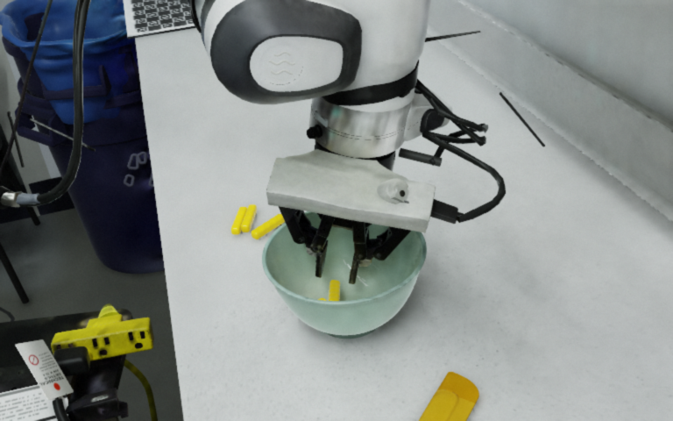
measured depth of the yellow spatula seen at (452, 408) (cm): 61.0
the spot at pixel (395, 369) vs the spot at pixel (136, 278) nearer camera: spot at pixel (395, 369)
distance from camera to the spot at pixel (599, 141) (cm): 95.5
